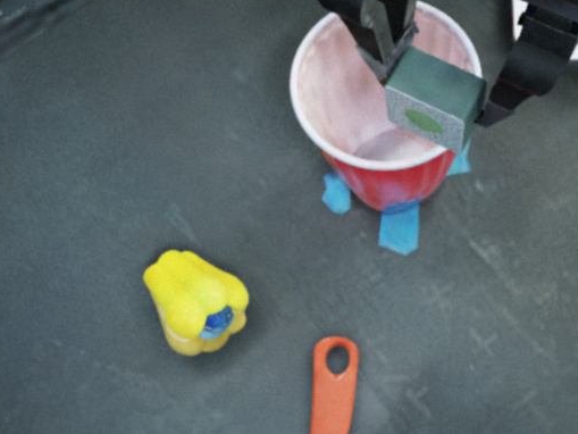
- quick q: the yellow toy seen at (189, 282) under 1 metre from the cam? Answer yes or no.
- Yes.
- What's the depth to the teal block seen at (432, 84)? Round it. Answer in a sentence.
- The range from the camera to the teal block seen at (432, 84) is 0.33 metres.
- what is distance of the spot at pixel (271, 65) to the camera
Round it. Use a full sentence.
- The distance between the camera and the spot at pixel (271, 65) comes out to 0.57 metres.
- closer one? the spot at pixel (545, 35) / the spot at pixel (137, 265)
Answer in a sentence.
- Between the spot at pixel (545, 35) and the spot at pixel (137, 265), the one that comes first in depth is the spot at pixel (545, 35).
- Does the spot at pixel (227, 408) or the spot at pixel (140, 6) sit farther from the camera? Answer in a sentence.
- Between the spot at pixel (227, 408) and the spot at pixel (140, 6), the object deeper in the scene is the spot at pixel (140, 6).
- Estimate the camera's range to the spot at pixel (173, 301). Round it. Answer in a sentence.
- The picture puts the spot at pixel (173, 301) at a depth of 0.47 metres.
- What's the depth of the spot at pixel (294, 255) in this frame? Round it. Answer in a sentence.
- The spot at pixel (294, 255) is at a depth of 0.52 metres.
